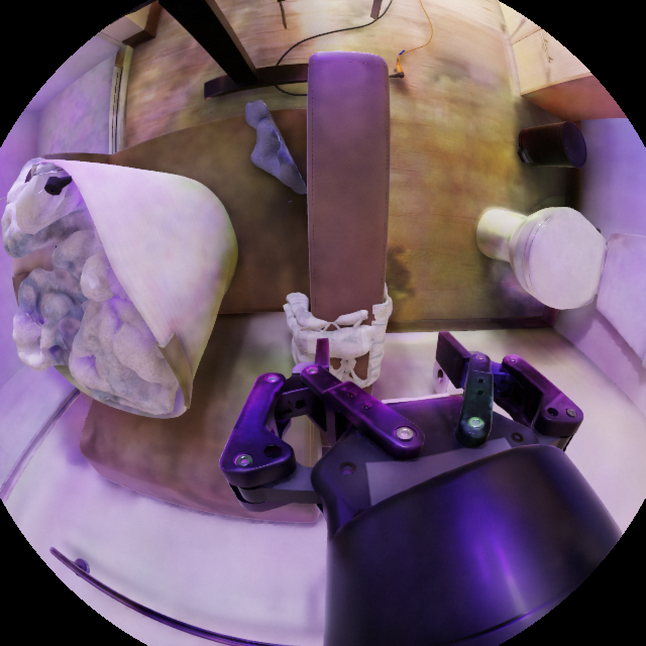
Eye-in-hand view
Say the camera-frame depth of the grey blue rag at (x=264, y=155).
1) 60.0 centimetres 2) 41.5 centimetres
2)

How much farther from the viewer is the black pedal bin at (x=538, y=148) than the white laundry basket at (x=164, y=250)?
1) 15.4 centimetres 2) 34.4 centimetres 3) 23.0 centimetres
2)

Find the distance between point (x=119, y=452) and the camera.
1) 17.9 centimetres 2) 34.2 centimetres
2)

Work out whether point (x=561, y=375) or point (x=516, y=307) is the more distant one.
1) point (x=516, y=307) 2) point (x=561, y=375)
1)

